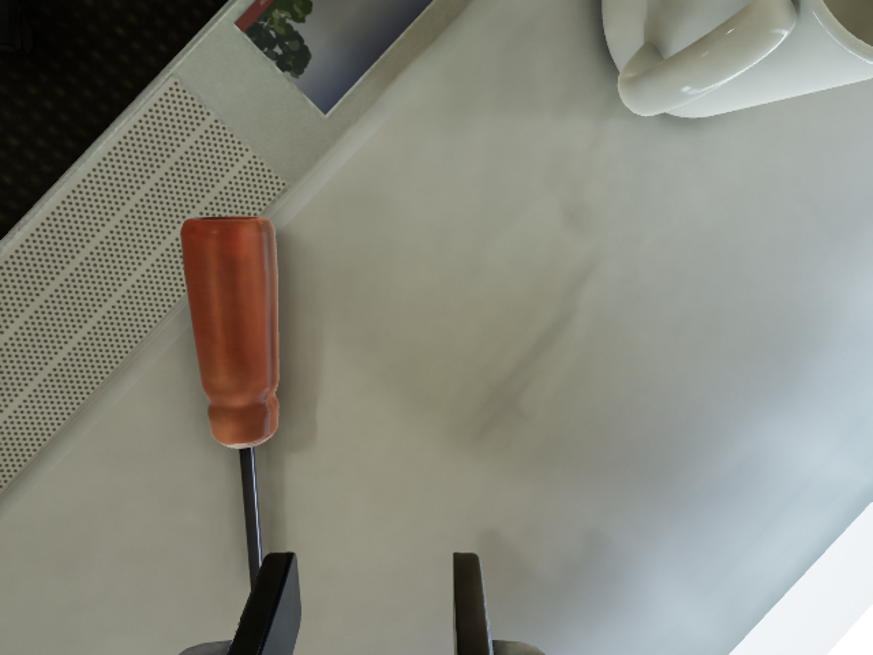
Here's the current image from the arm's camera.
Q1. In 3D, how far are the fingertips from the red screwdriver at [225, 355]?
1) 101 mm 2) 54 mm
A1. 1

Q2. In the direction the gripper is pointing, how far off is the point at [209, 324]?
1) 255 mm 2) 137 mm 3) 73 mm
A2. 3

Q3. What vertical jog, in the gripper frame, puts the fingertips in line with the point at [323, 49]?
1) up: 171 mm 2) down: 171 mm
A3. 1

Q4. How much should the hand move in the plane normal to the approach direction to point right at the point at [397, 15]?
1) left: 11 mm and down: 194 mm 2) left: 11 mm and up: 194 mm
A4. 2

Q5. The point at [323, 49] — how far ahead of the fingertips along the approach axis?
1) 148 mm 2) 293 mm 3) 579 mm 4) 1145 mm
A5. 2

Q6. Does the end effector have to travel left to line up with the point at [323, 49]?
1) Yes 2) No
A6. 1

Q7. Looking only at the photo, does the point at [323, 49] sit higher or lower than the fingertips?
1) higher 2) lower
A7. 1

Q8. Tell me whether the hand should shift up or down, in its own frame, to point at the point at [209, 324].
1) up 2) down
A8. 1

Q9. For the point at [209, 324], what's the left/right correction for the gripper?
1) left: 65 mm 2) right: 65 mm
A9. 1

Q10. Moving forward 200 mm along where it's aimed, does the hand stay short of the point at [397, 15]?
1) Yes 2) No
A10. 1

